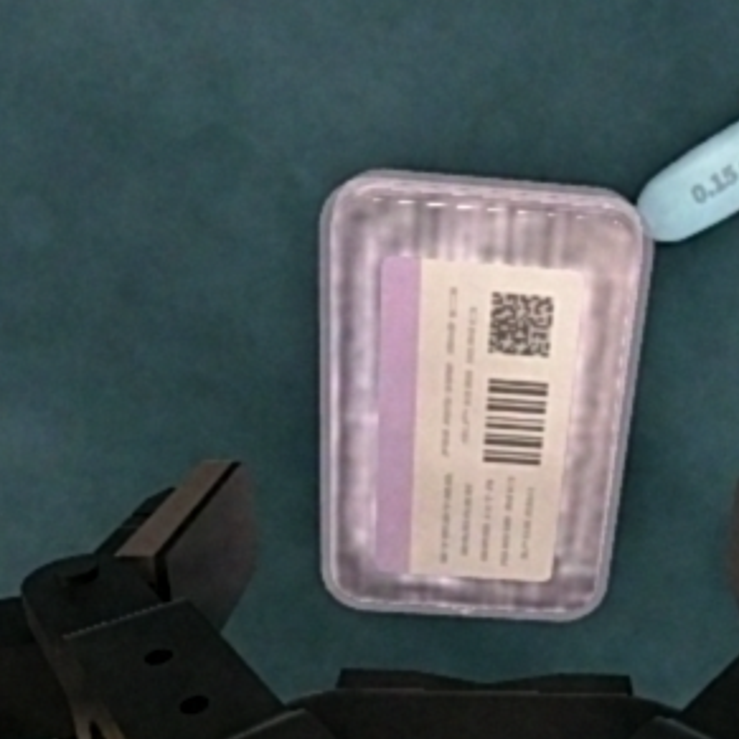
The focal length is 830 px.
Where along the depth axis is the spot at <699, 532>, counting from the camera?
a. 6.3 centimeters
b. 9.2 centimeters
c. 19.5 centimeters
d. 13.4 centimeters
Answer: c. 19.5 centimeters
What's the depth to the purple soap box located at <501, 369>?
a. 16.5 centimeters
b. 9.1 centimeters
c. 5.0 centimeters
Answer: a. 16.5 centimeters
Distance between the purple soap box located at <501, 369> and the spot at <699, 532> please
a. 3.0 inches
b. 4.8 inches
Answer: a. 3.0 inches
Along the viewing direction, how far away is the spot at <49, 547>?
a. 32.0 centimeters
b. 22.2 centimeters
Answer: b. 22.2 centimeters
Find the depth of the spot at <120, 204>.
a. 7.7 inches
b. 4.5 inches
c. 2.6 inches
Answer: a. 7.7 inches
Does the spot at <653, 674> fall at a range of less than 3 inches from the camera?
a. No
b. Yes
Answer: a. No
